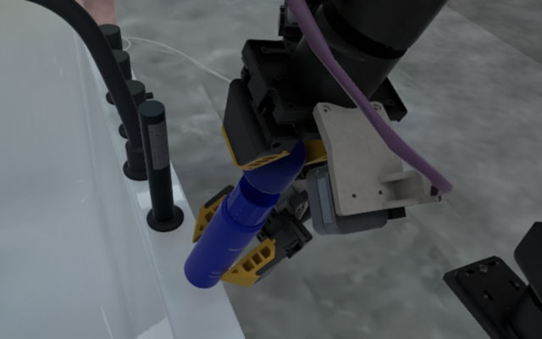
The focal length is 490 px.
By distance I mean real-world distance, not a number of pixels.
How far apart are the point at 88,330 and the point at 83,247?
0.234 metres

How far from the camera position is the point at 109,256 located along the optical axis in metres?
1.159

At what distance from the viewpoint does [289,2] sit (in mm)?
199

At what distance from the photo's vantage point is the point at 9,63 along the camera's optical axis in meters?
1.215

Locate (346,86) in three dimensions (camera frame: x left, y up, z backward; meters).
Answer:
(-0.031, 0.033, -0.200)

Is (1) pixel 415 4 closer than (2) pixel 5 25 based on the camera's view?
Yes

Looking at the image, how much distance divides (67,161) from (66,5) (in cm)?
86.8

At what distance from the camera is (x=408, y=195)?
11.25 inches

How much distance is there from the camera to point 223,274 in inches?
20.53

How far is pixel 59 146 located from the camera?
51.32 inches

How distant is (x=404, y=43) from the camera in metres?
0.267

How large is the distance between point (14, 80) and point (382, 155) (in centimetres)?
118.7

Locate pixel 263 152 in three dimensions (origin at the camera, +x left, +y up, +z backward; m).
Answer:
(0.005, 0.011, -0.314)

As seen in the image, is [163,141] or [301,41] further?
[163,141]

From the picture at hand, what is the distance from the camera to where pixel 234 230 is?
0.441 metres
